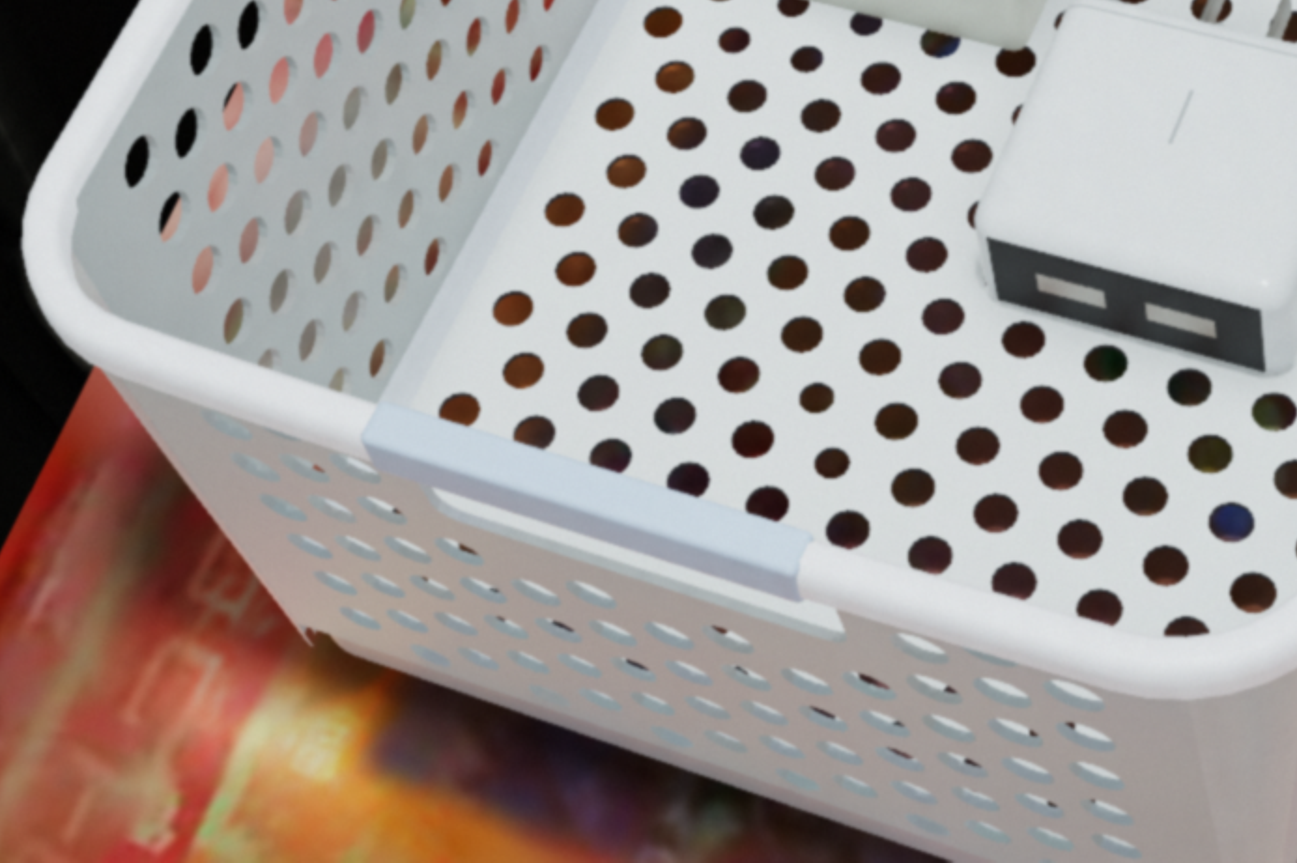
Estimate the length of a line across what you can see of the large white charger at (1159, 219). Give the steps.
True span ≈ 5.8 cm
Edges: (1117, 332), (1233, 28)
Span in pixels = √((1233 - 1117)² + (332 - 28)²) = 325 px
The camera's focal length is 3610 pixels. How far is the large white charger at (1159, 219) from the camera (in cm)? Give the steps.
Distance from the camera = focal length × true span / span in pixels = 3610 × 5.8 / 325 = 64.4 cm
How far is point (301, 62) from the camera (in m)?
0.609
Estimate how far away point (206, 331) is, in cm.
59.5
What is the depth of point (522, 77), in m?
0.677
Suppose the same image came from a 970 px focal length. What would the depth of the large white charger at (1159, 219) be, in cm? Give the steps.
Distance from the camera = focal length × true span / span in pixels = 970 × 5.8 / 325 = 17.3 cm
